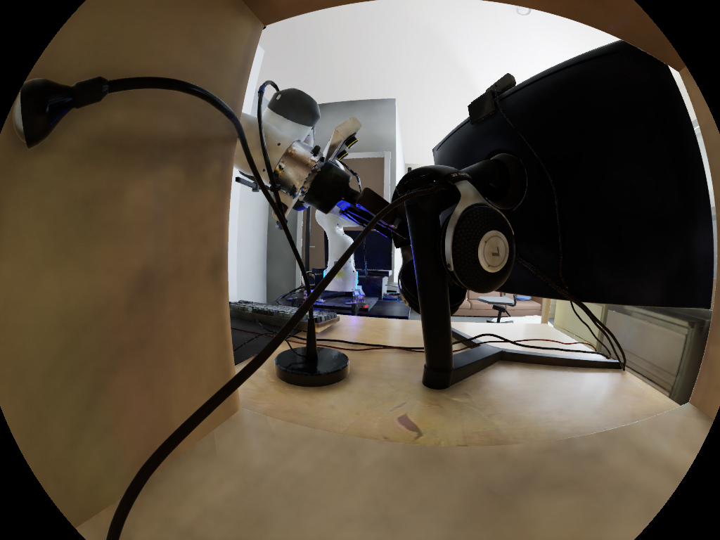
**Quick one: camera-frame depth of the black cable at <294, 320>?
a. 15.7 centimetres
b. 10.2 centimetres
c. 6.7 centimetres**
a. 15.7 centimetres

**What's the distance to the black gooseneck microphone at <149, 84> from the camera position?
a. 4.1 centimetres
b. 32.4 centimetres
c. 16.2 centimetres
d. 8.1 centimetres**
d. 8.1 centimetres

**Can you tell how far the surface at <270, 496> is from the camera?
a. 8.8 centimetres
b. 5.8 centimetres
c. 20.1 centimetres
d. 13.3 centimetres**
d. 13.3 centimetres

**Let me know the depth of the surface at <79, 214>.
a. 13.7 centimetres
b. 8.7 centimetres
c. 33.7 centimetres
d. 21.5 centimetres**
b. 8.7 centimetres

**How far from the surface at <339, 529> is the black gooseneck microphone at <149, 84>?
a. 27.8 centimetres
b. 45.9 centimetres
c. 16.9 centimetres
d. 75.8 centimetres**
a. 27.8 centimetres

